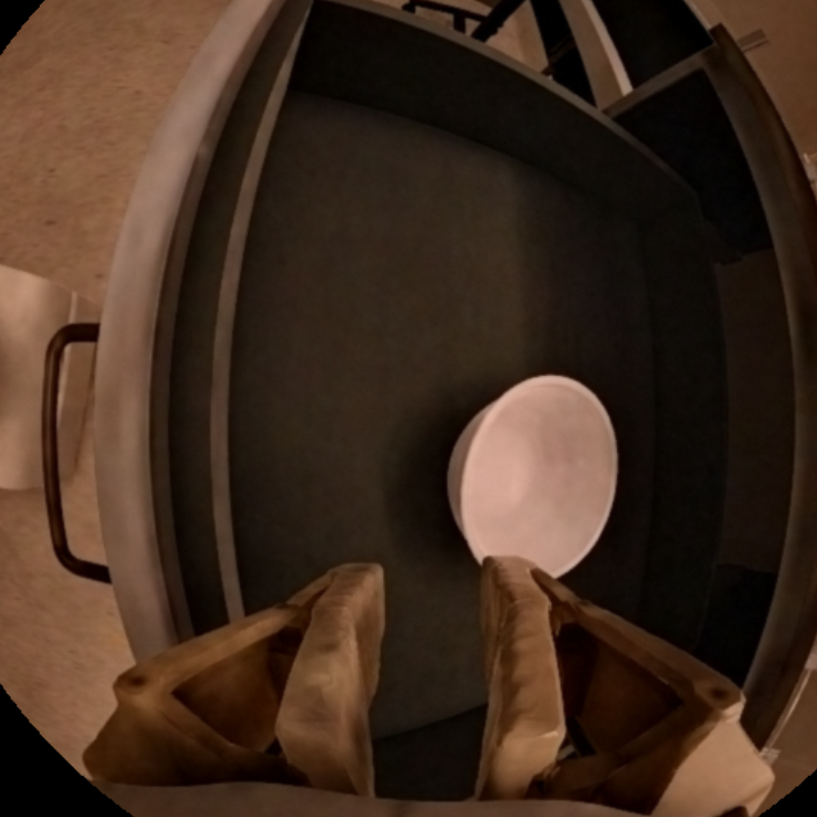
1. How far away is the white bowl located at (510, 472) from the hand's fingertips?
Approximately 17.6 cm
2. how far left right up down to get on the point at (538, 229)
8.9 cm to the right, then 22.2 cm up
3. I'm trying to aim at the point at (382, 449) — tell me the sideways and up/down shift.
3.7 cm to the left, then 3.4 cm up
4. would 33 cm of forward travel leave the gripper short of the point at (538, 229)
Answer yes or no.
No
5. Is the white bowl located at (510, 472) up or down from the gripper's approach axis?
Up
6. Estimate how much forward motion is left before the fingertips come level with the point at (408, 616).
Approximately 13.3 cm
